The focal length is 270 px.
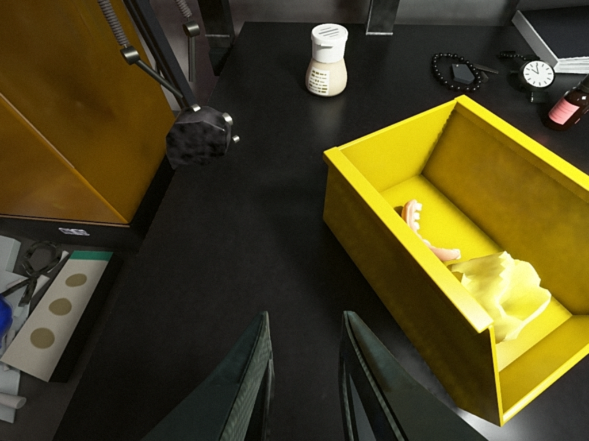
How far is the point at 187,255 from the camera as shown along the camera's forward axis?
0.22m

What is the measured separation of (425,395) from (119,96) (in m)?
0.41

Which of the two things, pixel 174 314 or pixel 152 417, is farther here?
pixel 174 314

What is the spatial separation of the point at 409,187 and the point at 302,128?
130 millimetres

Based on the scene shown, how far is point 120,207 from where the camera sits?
1.123 feet

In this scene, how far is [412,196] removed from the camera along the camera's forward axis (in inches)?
9.48

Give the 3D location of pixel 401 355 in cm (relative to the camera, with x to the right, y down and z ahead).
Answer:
(6.9, 8.7, 17.6)

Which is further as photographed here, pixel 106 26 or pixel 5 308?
pixel 5 308

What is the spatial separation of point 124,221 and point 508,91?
19.86 inches

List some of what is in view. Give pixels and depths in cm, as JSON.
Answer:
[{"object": "small brown bottle", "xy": [562, 109], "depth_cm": 27.2}, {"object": "cream container", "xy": [335, 73], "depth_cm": 30.7}, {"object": "spotted card box", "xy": [46, 353], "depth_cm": 33.1}, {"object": "dark grey pentagonal block", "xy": [462, 76], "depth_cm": 33.7}, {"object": "round white dial", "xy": [536, 79], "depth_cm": 31.2}]

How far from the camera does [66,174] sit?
283 mm

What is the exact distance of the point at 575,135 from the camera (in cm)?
28.3

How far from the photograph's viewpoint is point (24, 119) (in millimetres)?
226

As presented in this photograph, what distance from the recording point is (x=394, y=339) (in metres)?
0.18

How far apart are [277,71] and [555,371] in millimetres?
389

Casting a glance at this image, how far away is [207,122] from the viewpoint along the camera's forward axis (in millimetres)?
230

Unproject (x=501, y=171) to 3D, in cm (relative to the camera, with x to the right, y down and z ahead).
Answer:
(14.1, -3.3, 18.7)

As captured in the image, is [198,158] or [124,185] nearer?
[198,158]
